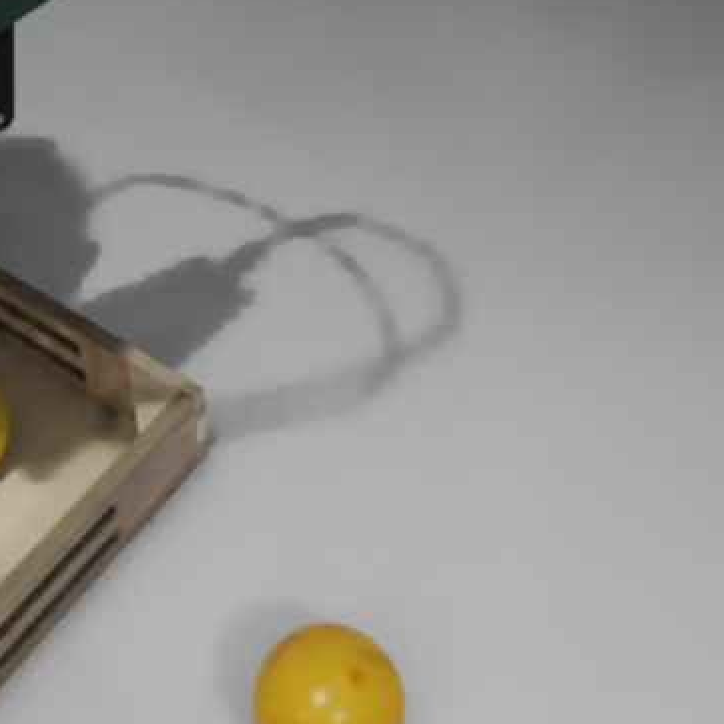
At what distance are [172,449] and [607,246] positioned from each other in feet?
0.90

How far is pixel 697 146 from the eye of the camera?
689mm

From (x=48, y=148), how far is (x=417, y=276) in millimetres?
228

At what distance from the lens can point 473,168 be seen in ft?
2.19

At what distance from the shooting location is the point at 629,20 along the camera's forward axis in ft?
2.48

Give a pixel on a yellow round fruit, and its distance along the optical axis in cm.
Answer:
[334,673], 41.3 cm

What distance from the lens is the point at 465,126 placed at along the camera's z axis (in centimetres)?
68.8

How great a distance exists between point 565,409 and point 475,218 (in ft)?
0.43

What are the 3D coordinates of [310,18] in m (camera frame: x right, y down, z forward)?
(-0.035, -0.214, 0.742)

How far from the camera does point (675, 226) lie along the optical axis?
0.65 metres

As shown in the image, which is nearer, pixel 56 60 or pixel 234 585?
pixel 234 585

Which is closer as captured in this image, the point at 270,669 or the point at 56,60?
the point at 270,669

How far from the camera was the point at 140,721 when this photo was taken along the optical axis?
0.45 metres

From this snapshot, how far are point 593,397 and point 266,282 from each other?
176 millimetres

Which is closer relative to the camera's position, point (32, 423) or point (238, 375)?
point (32, 423)

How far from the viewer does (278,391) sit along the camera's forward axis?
561mm

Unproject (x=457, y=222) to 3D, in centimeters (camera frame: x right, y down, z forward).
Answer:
(5.0, -7.5, 64.1)

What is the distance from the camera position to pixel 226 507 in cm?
51.8
